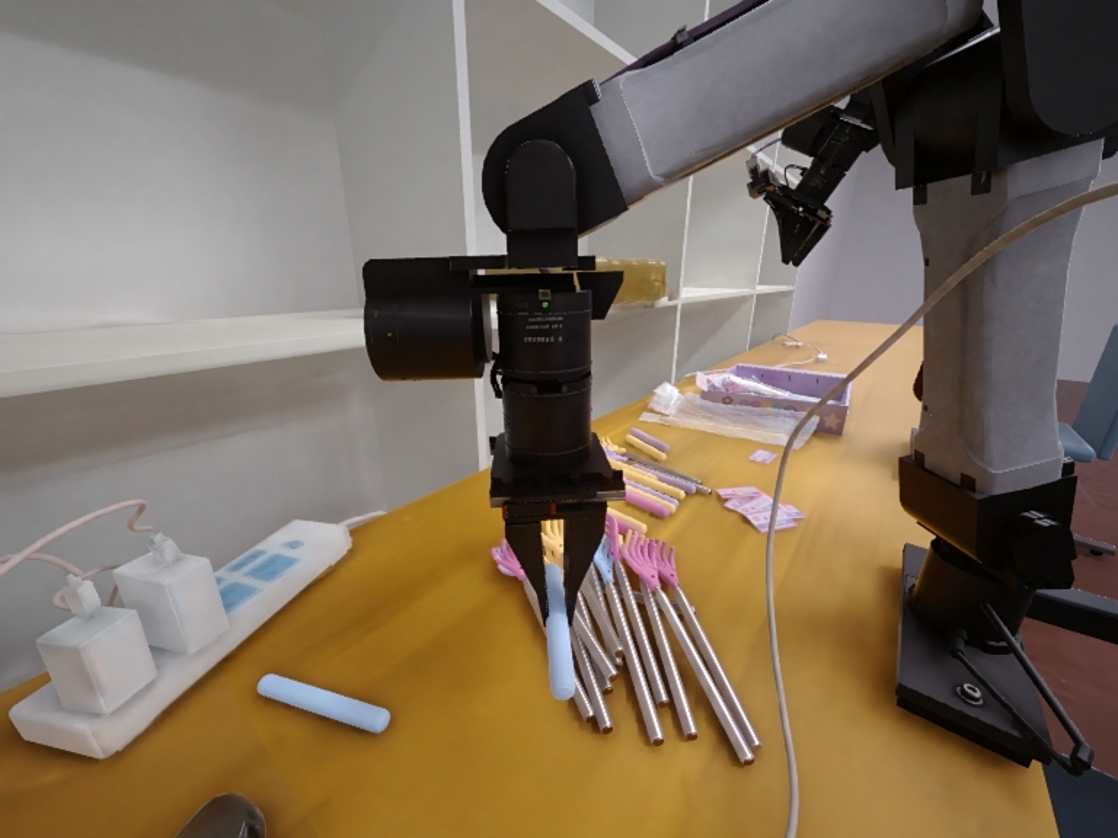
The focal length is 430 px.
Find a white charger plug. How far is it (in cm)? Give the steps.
Location: (172, 579)
Edges: (149, 552), (203, 644)
Size in pixels = √((203 - 149)² + (644 - 552)²) = 107 px
Actual size ≈ 7.7 cm
Depth = focal length × actual size / size in pixels = 430 × 7.7 / 107 = 30.9 cm
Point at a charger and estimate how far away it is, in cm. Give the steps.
Location: (86, 656)
Edges: (64, 575), (119, 703)
Size in pixels = √((119 - 64)² + (703 - 575)²) = 139 px
Actual size ≈ 8.8 cm
Depth = focal length × actual size / size in pixels = 430 × 8.8 / 139 = 27.2 cm
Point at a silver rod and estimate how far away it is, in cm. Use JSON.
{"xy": [612, 642], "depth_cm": 32.5}
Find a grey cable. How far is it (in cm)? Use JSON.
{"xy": [794, 819], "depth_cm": 21.4}
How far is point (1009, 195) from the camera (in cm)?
22.0
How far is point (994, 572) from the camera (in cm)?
30.4
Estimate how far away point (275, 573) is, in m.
0.39
